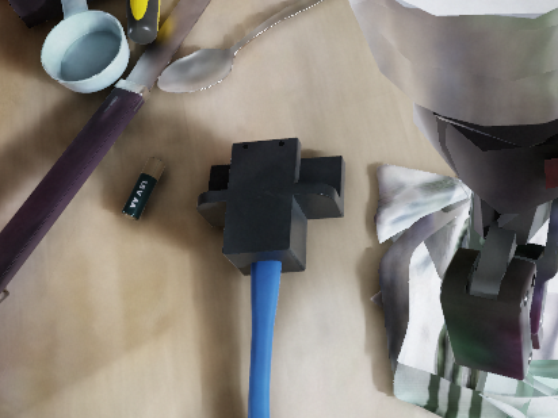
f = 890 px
Which object has the greater depth, pixel (520, 273) or the slotted spatula at pixel (80, 157)? Reply in plain English.
=> The slotted spatula at pixel (80, 157) is deeper.
Checking: how far is the light blue measuring cup at pixel (79, 49) from my camera right now (millimeters)? Reply in plain English.
=> About 775 mm from the camera.
Range to pixel (234, 100) (millimeters)? Reply in plain English.
=> Maybe 720 mm.
